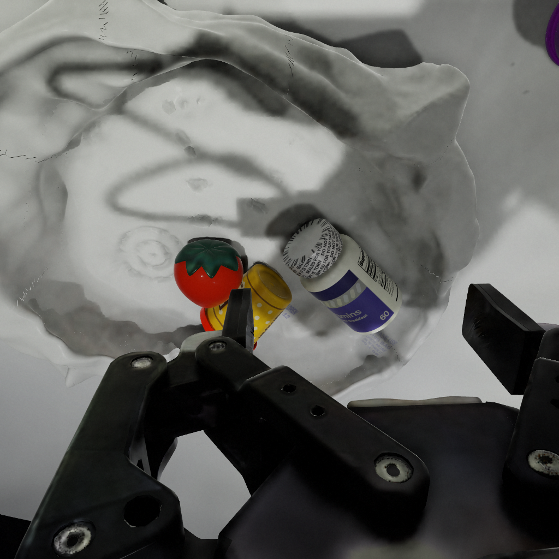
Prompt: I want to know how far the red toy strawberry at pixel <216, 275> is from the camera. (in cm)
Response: 28.4 cm.

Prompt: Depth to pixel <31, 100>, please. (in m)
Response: Estimated at 0.220 m.

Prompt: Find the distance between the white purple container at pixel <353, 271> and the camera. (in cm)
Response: The camera is 28.7 cm from the white purple container at pixel <353, 271>.

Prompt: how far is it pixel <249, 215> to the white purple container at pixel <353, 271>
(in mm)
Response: roughly 80 mm

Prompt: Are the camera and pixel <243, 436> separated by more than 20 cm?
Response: no

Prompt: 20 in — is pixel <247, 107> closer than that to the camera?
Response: yes

